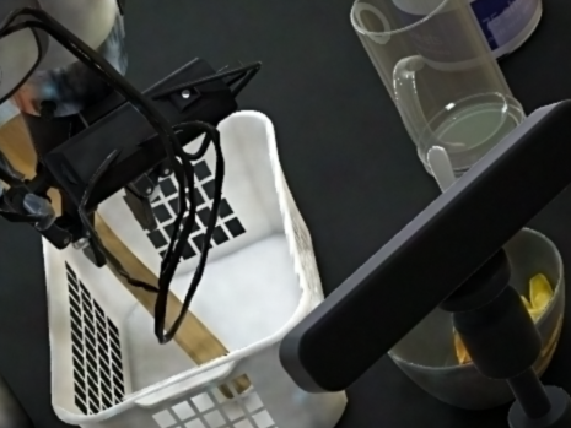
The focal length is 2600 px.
(1) how far away is the surface at [456, 348] from the surface at [173, 114]
Answer in a sentence.
Solution: I'd say 0.28 metres.
(2) Say the depth of the surface at [173, 114]. Tell me briefly.
Solution: Depth: 1.73 metres.
(3) Report the depth value at the surface at [553, 122]. Tell me briefly.
Solution: About 1.12 metres from the camera.
(4) What is the distance between the camera and the surface at [328, 102]? Tell me briefly.
Solution: Looks like 2.15 metres.
(5) Has the surface at [27, 404] got more than 5 metres of space between it and the camera? Reply YES or NO.
Solution: NO
(6) What's the spatial distance between the surface at [553, 122] and the surface at [64, 294]? Answer in a sentence.
Solution: My estimate is 0.86 metres.
(7) In this picture, how far from the camera is the surface at [64, 294]? Tell me briefly.
Solution: Estimated at 1.93 metres.
